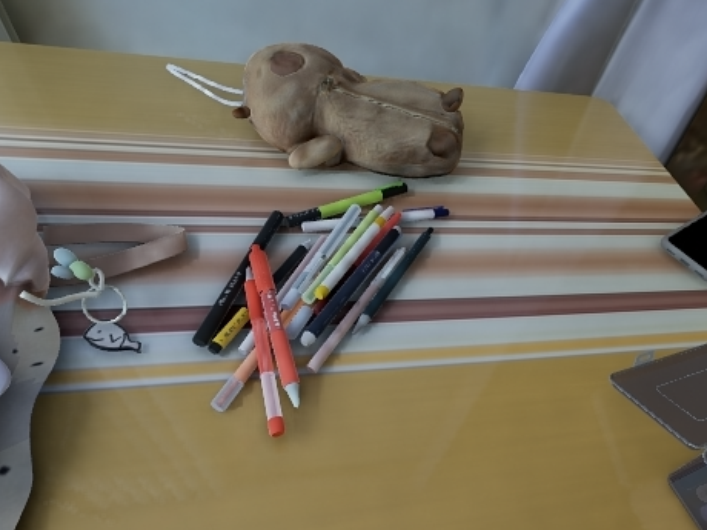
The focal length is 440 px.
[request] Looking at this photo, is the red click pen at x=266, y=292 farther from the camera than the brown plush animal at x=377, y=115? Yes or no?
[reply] No.
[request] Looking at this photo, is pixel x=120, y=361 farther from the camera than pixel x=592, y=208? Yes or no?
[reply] No.
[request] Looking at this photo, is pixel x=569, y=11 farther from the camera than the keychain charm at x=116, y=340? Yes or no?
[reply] Yes.
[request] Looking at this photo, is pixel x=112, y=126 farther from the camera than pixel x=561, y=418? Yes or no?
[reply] Yes.
